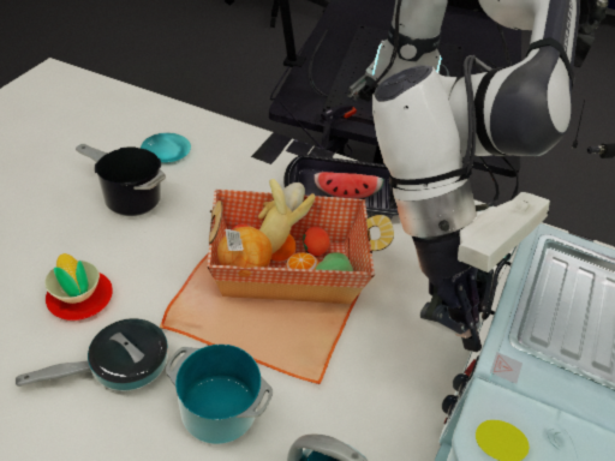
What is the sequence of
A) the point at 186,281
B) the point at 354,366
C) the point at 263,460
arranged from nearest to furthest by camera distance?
the point at 263,460, the point at 354,366, the point at 186,281

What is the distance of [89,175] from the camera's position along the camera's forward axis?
46.33 inches

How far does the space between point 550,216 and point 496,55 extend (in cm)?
101.1

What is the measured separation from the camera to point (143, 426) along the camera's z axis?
0.821m

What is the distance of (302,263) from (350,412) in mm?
257

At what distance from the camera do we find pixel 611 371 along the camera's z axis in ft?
2.371

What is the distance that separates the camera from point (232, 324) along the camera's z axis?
954 millimetres

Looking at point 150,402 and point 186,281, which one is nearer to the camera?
point 150,402

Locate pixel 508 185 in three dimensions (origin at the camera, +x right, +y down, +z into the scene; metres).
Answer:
(0.874, -0.196, 2.568)

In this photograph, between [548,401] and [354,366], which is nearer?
[548,401]

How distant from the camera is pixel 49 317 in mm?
933

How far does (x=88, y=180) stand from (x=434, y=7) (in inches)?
31.58

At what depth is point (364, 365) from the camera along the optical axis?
0.926m

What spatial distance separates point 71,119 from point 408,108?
934mm

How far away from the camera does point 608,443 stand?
0.638 meters

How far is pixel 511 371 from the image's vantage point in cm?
70.1

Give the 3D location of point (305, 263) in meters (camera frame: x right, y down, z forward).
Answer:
(-0.003, 0.056, 0.996)
